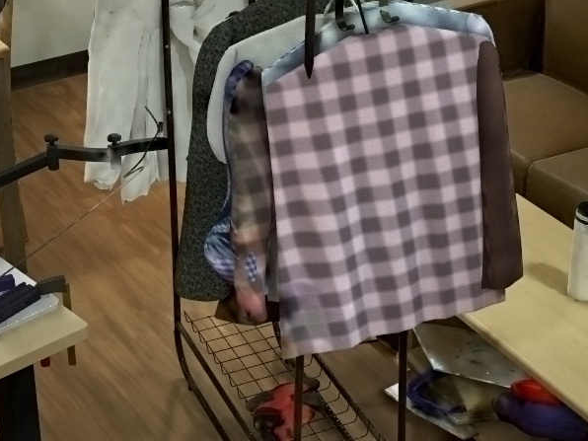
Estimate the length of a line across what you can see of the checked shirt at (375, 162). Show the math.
Physical size ≈ 57.1 cm
Endpoints: (231, 179), (509, 147)
Apparent size = √((509 - 231)² + (179 - 147)²) = 280 px
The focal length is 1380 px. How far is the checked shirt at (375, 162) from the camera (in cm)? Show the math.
Distance from the camera = focal length × physical size / apparent size = 1380 × 57.1 / 280 = 281.4 cm
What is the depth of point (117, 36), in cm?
341.6
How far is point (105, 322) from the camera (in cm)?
415.6
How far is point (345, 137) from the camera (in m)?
2.751
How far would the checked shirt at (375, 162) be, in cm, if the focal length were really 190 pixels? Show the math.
Distance from the camera = focal length × physical size / apparent size = 190 × 57.1 / 280 = 38.7 cm
